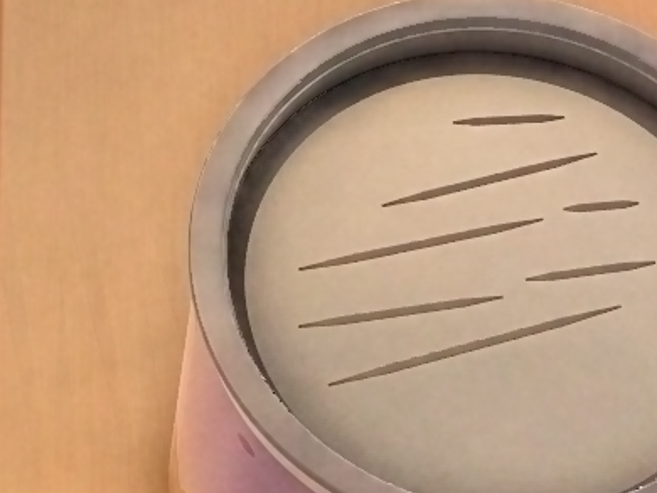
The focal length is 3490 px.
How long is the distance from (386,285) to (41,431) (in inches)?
2.34

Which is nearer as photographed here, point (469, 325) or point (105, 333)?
point (469, 325)

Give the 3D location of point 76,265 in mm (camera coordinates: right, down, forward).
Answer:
(-30, 2, 415)

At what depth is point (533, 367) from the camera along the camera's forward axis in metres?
0.36

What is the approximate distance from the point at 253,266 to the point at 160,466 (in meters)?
0.05

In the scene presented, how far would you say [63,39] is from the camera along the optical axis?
0.43 metres

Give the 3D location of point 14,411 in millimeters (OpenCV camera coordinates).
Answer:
(-36, 19, 405)

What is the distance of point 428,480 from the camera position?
0.35 metres

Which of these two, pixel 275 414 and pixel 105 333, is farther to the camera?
pixel 105 333

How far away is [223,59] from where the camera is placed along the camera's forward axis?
0.43 m

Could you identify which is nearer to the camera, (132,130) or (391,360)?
(391,360)

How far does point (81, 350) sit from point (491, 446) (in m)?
0.07

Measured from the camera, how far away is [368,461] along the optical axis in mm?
352

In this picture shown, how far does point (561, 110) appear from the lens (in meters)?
0.38

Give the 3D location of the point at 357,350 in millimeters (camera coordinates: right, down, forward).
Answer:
(3, 11, 358)

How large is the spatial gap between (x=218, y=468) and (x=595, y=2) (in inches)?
3.97

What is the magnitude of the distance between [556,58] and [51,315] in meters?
0.07

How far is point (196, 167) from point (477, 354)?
0.242ft

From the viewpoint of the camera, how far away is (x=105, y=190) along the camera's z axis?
1.378 ft

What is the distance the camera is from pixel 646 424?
1.171 ft

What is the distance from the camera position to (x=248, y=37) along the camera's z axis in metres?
0.43
